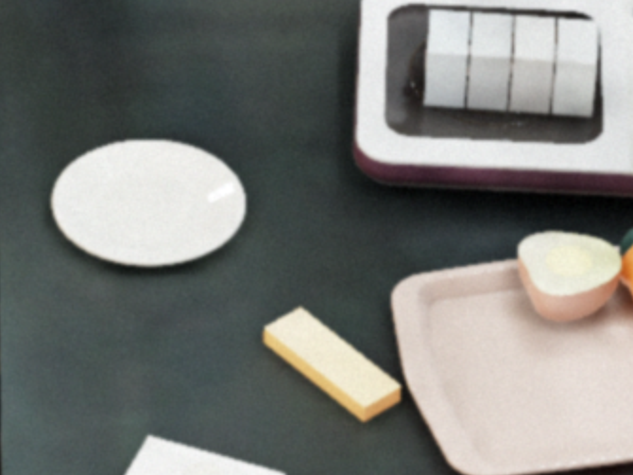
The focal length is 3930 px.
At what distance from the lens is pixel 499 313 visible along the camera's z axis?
1970mm

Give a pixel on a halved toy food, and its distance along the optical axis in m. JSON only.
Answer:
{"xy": [567, 265], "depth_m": 1.952}

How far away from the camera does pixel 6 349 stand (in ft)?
6.369

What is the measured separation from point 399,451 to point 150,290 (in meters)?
0.168

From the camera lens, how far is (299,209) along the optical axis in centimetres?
203.0

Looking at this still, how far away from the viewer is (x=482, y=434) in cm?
190.2

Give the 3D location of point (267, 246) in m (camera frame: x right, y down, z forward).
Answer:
(-0.025, 0.005, 2.007)

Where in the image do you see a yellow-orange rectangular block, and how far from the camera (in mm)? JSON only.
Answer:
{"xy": [365, 394], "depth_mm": 1910}

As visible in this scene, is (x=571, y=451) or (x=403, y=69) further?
(x=403, y=69)

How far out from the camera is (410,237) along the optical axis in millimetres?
2016

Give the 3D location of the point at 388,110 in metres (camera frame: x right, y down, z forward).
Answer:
(0.037, -0.066, 2.041)

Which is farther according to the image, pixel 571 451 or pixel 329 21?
pixel 329 21

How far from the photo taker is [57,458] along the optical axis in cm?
188.3

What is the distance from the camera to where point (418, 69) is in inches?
81.43

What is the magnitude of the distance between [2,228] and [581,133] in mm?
302

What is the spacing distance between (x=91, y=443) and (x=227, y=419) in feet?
0.223

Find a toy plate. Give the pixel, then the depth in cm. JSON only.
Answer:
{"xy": [161, 222], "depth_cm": 201.4}

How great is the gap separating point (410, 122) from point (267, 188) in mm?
82

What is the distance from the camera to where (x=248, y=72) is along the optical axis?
2116mm
